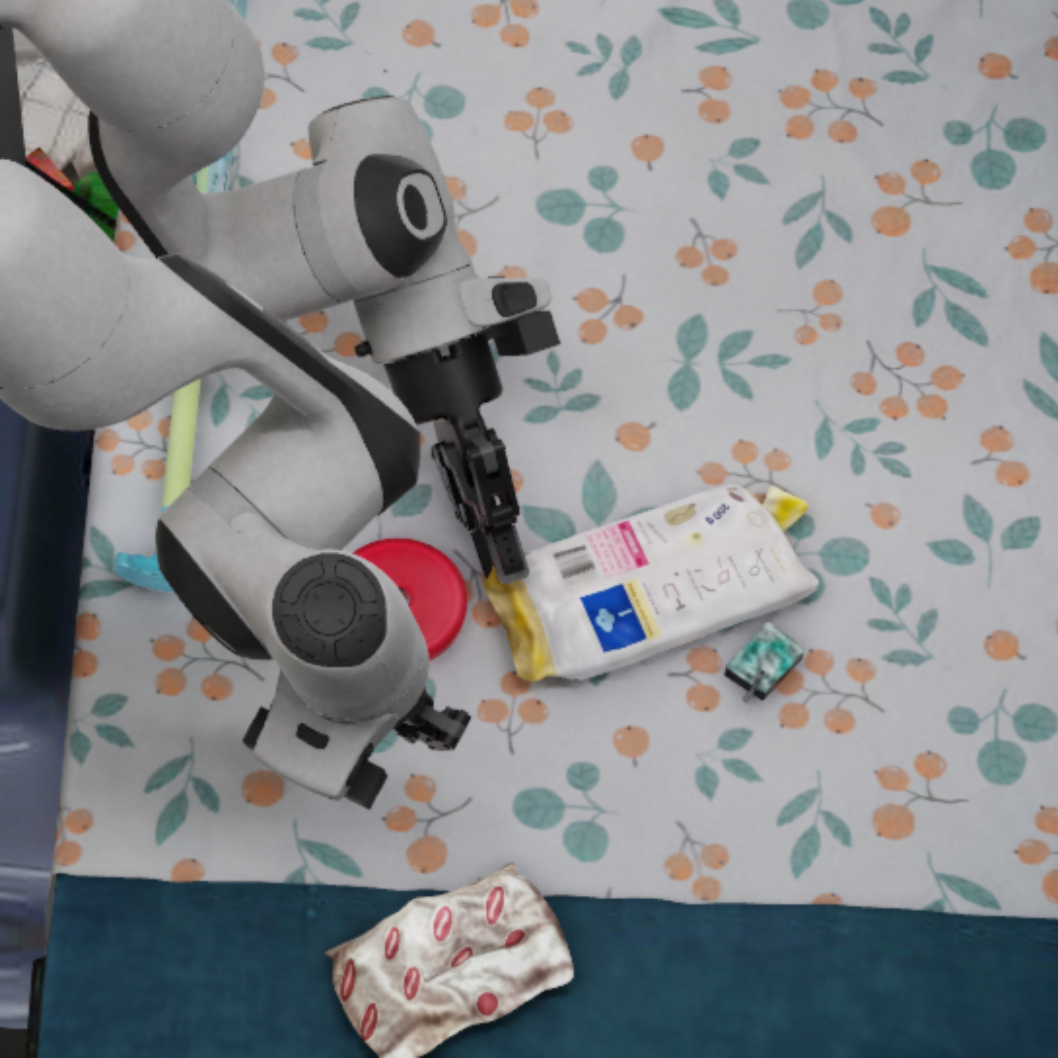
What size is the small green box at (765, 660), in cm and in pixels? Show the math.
Actual size ≈ 4.9 cm
Endpoints: (740, 686), (789, 637)
Size in pixels = √((789 − 740)² + (686 − 637)²) = 69 px
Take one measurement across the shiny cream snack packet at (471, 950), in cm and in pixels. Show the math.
Actual size ≈ 15.6 cm
Endpoints: (346, 1013), (552, 910)
Size in pixels = √((552 − 346)² + (1013 − 910)²) = 230 px
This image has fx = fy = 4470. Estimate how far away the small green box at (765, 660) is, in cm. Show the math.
Distance = focal length × actual size / size in pixels = 4470 × 4.9 / 69 = 317.4 cm
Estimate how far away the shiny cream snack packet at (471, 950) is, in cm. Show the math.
Distance = focal length × actual size / size in pixels = 4470 × 15.6 / 230 = 303.2 cm
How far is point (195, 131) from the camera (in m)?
2.820
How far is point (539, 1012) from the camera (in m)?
3.034
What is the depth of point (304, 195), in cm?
301.3
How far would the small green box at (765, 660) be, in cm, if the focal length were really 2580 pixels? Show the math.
Distance = focal length × actual size / size in pixels = 2580 × 4.9 / 69 = 183.2 cm
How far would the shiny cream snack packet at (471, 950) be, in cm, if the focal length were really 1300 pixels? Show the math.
Distance = focal length × actual size / size in pixels = 1300 × 15.6 / 230 = 88.2 cm
